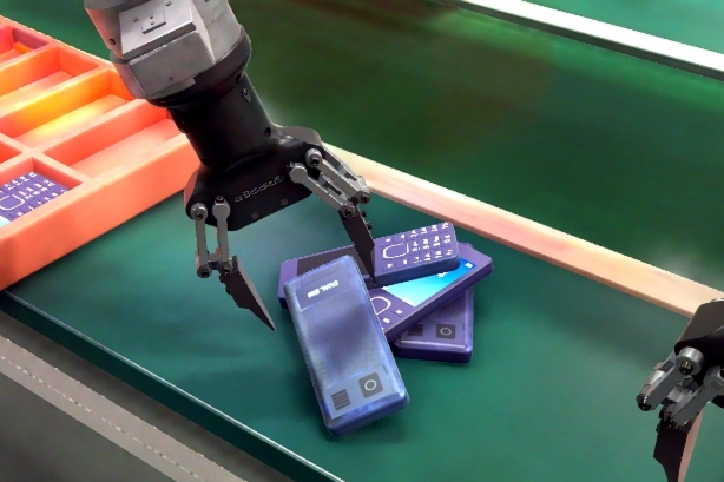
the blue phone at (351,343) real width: 6 cm
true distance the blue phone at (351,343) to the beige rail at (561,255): 22 cm
